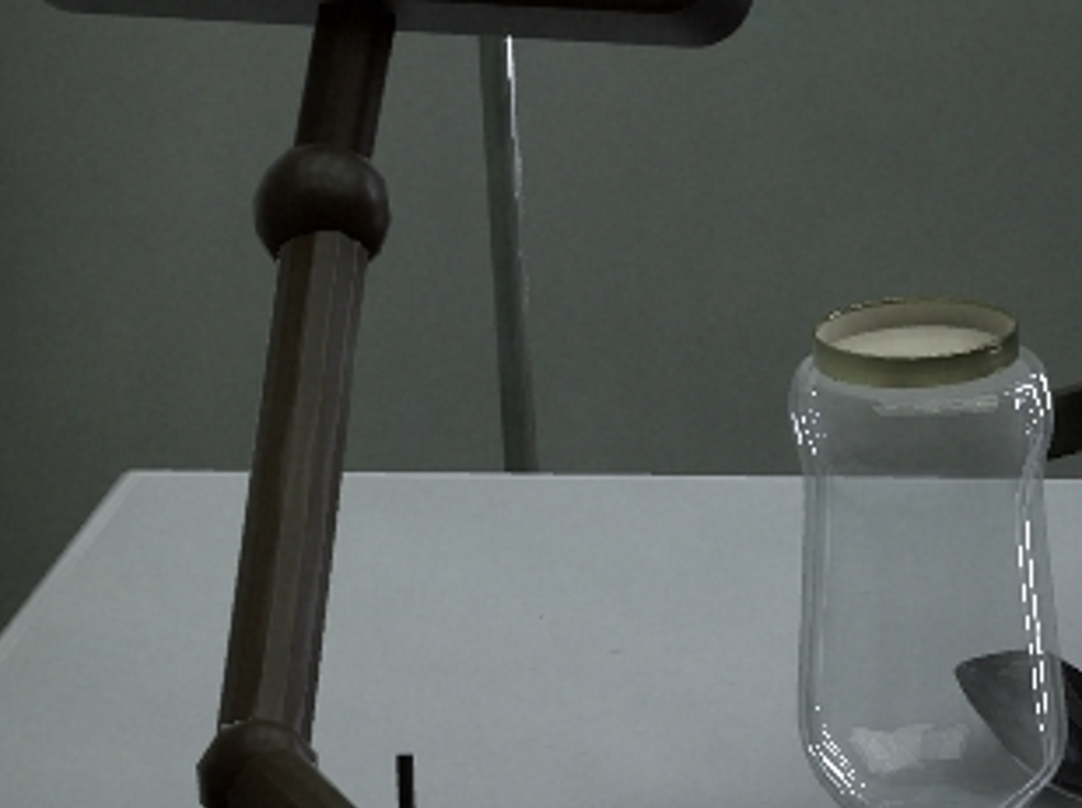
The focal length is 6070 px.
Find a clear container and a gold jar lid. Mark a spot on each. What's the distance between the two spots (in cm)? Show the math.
Clear container: at (905, 561), depth ≈ 190.7 cm
Gold jar lid: at (950, 323), depth ≈ 195.5 cm
Difference across the image ≈ 7.8 cm
Depth difference = 195.5 − 190.7 = 4.8 cm
Total distance = √(difference across the image² + depth difference²) = √(7.8² + 4.8²) = 9.2 cm
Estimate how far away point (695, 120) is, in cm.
273.8
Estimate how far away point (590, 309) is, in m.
2.78
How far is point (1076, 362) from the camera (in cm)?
274.1
